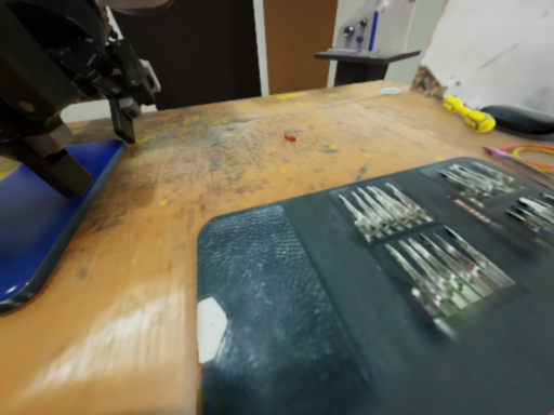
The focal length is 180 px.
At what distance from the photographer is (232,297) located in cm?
7.8

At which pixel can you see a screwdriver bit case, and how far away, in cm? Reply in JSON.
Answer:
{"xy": [312, 304], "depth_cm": 7.4}

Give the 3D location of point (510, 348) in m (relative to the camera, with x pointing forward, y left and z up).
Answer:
(0.062, -0.079, -0.048)

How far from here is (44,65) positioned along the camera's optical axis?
3.29 inches

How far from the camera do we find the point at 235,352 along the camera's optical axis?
64 millimetres

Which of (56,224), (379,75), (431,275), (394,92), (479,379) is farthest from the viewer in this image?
(379,75)

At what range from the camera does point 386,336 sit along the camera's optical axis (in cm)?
6.6

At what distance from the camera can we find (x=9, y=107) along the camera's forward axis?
81 millimetres

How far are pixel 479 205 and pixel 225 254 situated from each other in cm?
15.0

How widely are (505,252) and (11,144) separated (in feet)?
0.793

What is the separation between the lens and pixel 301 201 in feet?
0.386

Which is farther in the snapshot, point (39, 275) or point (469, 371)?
point (39, 275)

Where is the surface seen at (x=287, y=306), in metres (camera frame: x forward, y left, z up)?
(0.074, -0.004, -0.040)

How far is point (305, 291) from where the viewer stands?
0.256 feet

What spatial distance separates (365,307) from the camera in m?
0.073

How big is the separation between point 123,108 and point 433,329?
0.902 feet

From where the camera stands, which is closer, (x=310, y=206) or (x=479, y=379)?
(x=479, y=379)

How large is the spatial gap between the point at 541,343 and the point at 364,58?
629mm

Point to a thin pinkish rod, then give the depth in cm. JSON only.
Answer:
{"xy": [511, 161], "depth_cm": 13.9}
